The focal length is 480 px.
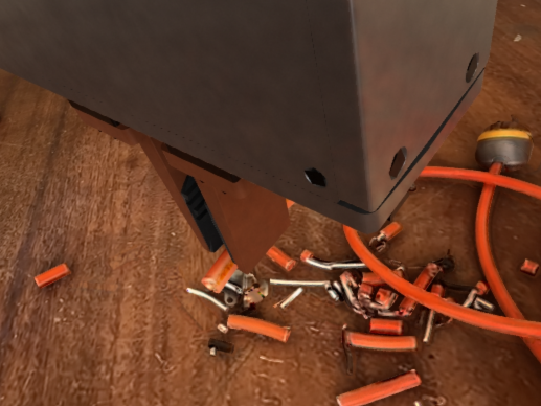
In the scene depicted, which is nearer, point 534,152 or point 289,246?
point 289,246

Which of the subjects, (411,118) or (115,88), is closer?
(411,118)

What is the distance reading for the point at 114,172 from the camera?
1.247ft

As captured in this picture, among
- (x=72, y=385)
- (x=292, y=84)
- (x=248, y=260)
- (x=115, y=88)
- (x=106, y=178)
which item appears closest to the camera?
(x=292, y=84)

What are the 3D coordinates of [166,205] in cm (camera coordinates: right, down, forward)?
(-7.7, 0.2, 35.0)

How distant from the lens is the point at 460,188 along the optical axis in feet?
1.15

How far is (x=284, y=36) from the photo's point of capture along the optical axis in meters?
0.06

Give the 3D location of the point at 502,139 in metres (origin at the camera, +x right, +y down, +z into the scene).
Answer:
(0.160, -0.044, 0.333)

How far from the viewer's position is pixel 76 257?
0.32 m

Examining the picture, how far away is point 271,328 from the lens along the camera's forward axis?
265 mm

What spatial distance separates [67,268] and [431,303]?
22.1 centimetres

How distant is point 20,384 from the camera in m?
0.25

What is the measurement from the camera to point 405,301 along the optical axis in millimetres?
272

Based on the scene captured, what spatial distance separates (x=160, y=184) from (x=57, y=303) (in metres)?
0.12

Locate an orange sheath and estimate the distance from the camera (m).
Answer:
(358, 393), 0.237 m

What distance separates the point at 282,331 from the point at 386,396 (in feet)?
0.20

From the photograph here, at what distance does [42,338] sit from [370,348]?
188 mm

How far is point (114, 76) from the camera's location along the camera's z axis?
10.0 cm
